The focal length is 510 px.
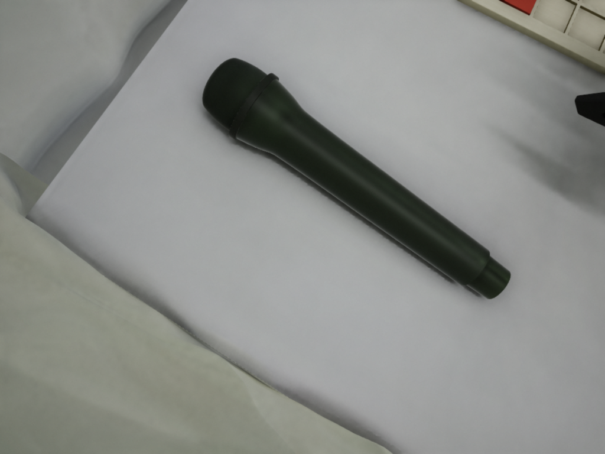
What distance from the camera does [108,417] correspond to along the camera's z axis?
0.402 feet

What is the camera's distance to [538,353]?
1.171ft

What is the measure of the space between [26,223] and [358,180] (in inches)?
7.53

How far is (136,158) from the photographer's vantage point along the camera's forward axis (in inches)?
13.86

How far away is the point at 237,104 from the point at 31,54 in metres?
0.117

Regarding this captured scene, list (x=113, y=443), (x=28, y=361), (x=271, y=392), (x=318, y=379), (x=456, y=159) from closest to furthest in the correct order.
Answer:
(x=113, y=443) < (x=28, y=361) < (x=271, y=392) < (x=318, y=379) < (x=456, y=159)

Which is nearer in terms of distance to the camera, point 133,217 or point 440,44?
point 133,217

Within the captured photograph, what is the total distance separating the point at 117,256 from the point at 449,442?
259 millimetres

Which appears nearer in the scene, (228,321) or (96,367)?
(96,367)

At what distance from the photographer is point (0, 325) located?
0.153 metres

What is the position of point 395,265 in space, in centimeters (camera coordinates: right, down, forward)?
(6.6, 2.7, 35.7)

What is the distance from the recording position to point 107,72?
34.8cm

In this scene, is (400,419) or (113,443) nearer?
(113,443)

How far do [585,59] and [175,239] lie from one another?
0.328 metres

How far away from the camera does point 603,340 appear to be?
0.362 metres

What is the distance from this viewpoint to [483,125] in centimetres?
37.3

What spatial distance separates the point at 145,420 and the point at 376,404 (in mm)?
247

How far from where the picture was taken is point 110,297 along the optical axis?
0.286 metres

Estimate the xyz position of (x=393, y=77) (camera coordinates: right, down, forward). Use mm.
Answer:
(67, -110, 373)

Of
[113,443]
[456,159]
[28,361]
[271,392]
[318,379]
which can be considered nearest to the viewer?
[113,443]

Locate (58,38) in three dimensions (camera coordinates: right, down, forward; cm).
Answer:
(-13.7, -10.6, 28.5)

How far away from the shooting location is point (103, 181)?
0.349m

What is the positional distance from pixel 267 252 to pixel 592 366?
0.244m
